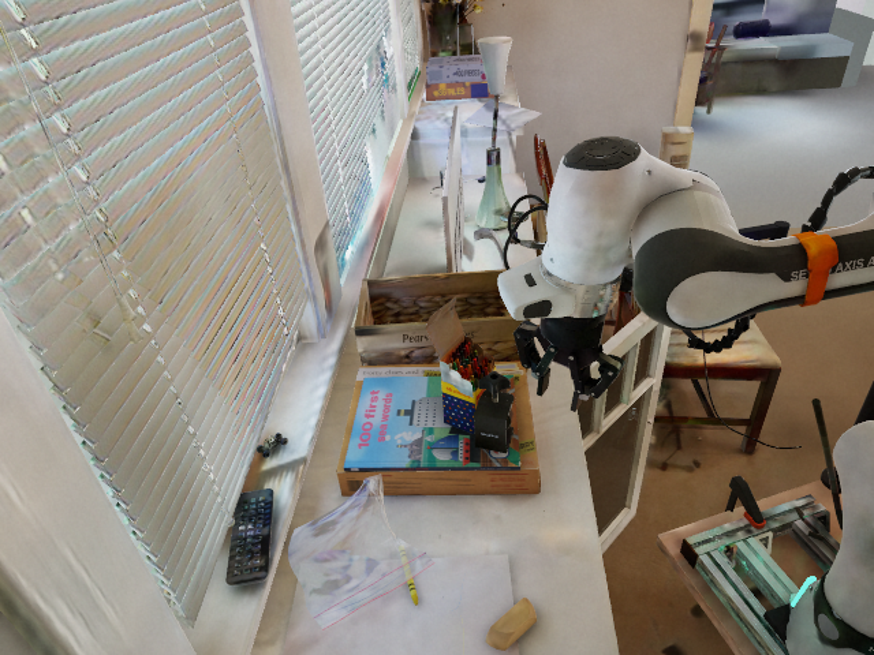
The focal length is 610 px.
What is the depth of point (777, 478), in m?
2.233
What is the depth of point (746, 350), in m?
2.137
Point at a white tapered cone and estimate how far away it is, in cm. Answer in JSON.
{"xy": [497, 45], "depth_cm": 175.2}
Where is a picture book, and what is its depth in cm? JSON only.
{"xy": [389, 430], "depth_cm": 93.6}
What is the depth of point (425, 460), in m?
0.881
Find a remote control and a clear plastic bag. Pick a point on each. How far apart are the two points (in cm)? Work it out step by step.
Remote control: at (242, 561), depth ≈ 72.9 cm
Clear plastic bag: at (355, 542), depth ≈ 78.0 cm
Gap in the image plane ≈ 12.9 cm
Depth gap = 78.0 − 72.9 = 5.1 cm
Straight-line distance = √(gap in the image plane² + depth gap²) = √(12.9² + 5.1²) = 13.9 cm
